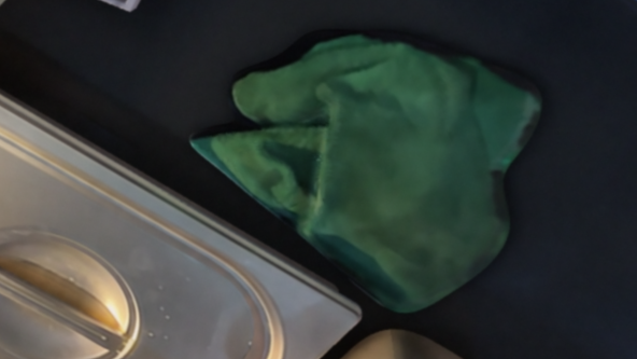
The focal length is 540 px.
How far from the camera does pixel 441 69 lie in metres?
0.281

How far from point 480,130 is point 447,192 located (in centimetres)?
4.1

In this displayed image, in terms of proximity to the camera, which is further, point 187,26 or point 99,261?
point 99,261

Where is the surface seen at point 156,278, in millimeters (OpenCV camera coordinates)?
(-104, 63, 339)

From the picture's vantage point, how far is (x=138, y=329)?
36.4 cm

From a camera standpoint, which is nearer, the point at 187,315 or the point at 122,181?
the point at 122,181

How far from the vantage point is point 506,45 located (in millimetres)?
280

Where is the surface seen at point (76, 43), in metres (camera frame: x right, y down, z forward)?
(-0.133, -0.074, 0.280)

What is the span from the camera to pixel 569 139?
0.305 m

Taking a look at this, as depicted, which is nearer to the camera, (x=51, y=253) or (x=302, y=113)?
(x=302, y=113)

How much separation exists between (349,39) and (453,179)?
101 mm

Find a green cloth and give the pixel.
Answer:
[342, 123]

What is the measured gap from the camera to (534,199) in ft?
1.065

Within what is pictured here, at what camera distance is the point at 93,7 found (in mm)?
270

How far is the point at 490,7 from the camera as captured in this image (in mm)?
270

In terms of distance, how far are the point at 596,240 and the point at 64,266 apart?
13.28 inches

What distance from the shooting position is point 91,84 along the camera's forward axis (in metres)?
0.291

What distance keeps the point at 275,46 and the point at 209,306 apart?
0.175m
